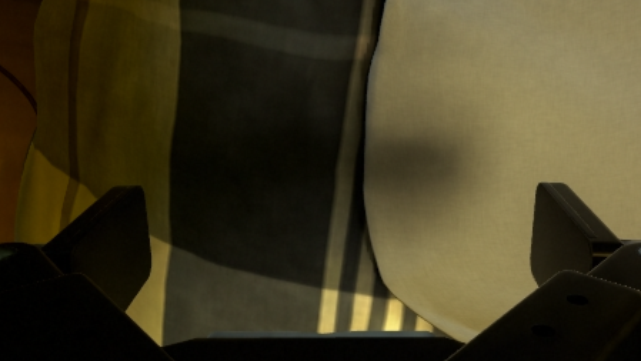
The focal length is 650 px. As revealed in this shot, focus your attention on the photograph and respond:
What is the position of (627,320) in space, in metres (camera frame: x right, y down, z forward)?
(0.035, 0.016, 0.072)

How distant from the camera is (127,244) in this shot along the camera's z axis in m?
0.136

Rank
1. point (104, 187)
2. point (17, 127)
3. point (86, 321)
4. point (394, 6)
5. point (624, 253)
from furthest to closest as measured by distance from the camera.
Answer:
point (17, 127), point (104, 187), point (394, 6), point (624, 253), point (86, 321)

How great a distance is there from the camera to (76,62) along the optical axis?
0.261m

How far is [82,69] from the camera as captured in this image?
25.8cm

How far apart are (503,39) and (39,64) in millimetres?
208

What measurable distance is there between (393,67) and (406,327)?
0.300 ft

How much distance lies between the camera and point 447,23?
18.3cm

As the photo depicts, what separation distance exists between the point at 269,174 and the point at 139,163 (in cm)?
5.2

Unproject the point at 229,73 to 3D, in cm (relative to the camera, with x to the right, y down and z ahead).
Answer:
(-2.8, -3.3, 20.0)

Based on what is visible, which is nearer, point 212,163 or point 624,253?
point 624,253

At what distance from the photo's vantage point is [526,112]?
0.188 m

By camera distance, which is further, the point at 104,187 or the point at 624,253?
the point at 104,187

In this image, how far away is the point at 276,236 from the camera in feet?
0.704

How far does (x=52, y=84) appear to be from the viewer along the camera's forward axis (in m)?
0.282

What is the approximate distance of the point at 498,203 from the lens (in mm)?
198

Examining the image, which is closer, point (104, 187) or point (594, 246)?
point (594, 246)

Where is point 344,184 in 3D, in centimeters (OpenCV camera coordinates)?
(0.8, 0.1, 21.0)

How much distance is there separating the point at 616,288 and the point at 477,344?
0.074 feet

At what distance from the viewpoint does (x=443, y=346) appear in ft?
0.259

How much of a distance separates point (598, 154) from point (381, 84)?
2.71 inches

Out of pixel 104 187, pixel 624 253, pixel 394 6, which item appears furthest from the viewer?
pixel 104 187

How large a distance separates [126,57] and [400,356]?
186 millimetres
